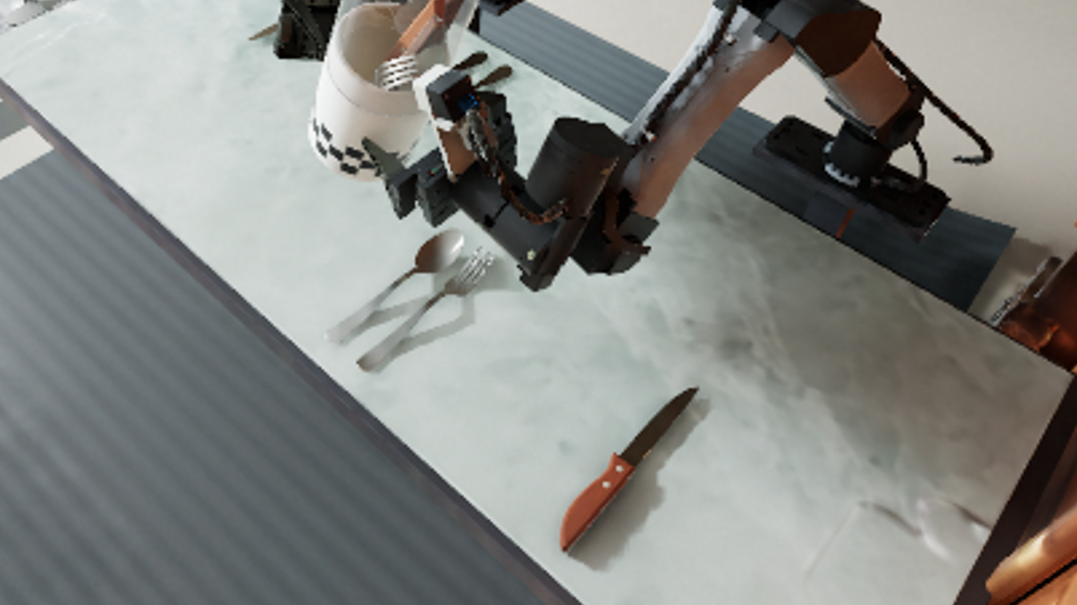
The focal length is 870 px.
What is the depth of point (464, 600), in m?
0.99
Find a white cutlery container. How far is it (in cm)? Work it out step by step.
Position in the image: (346, 121)
Opposite edges: (313, 105), (409, 157)
Size in pixels = sqrt((409 - 313)^2 + (157 - 105)^2) = 109 px
True size ≈ 10.4 cm
Distance from the camera = focal length * true size / size in pixels = 870 * 10.4 / 109 = 83.0 cm
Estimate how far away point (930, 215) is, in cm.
97.5
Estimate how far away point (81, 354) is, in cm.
121.5
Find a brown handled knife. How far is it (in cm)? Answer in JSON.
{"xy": [588, 499], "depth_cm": 74.3}
